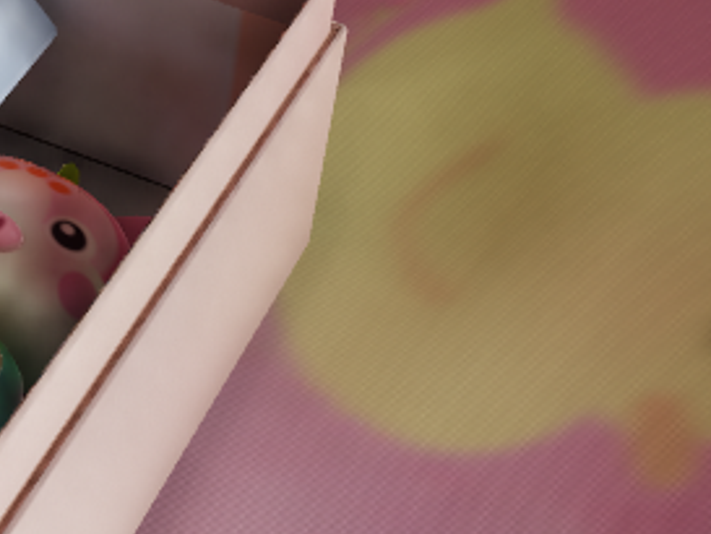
1. Looking at this photo, what's the depth of the surface at [285, 201]?
approx. 33.8 centimeters
2. Tell me the distance between the camera and the surface at [311, 19].
approx. 31.7 centimeters
3. checking depth order, the surface at [95, 69] or the surface at [233, 256] nearer the camera?
the surface at [233, 256]
